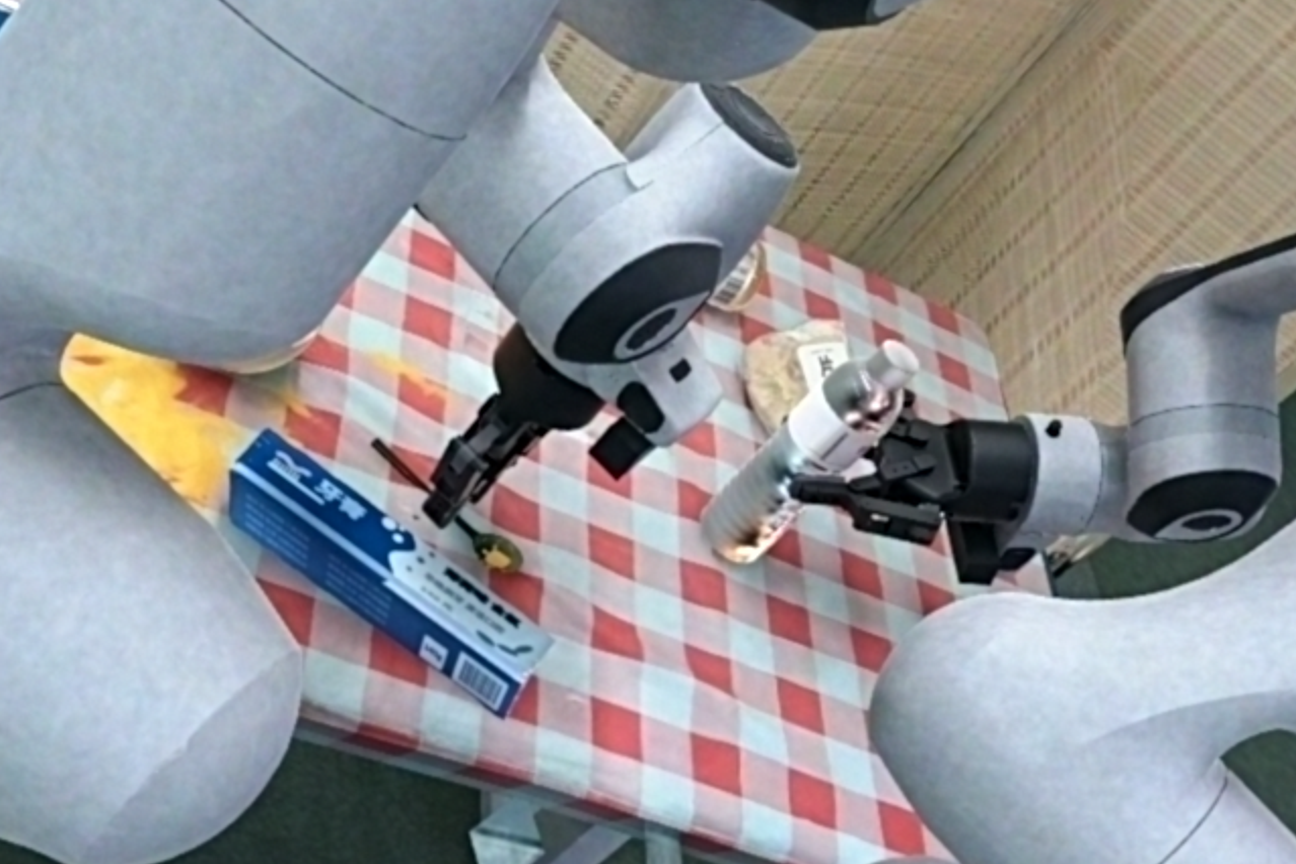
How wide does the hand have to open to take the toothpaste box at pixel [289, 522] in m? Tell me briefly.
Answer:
Maybe 0.061 m.
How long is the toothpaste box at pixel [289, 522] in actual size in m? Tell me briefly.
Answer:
That's around 0.223 m.
